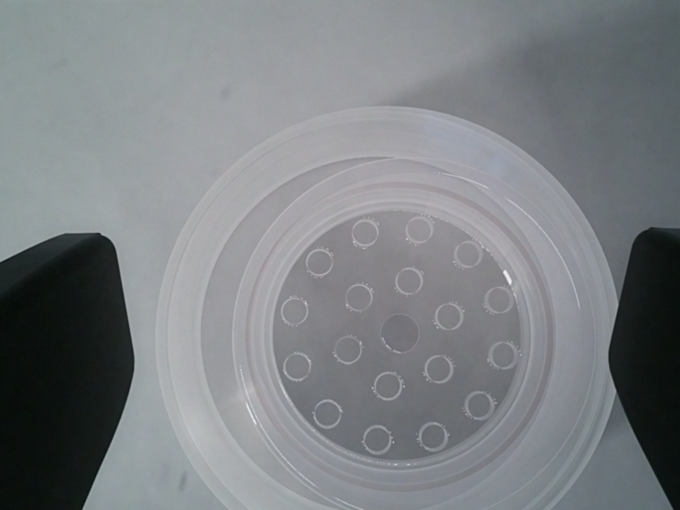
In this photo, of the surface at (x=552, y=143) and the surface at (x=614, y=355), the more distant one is the surface at (x=552, y=143).
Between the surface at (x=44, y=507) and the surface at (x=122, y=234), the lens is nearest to the surface at (x=44, y=507).
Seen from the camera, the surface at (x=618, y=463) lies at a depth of 14.6 cm.
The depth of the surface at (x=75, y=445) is 7.4 cm.
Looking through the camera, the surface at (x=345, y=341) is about 14.9 cm away.
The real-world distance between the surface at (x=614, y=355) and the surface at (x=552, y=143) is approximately 7.5 cm.
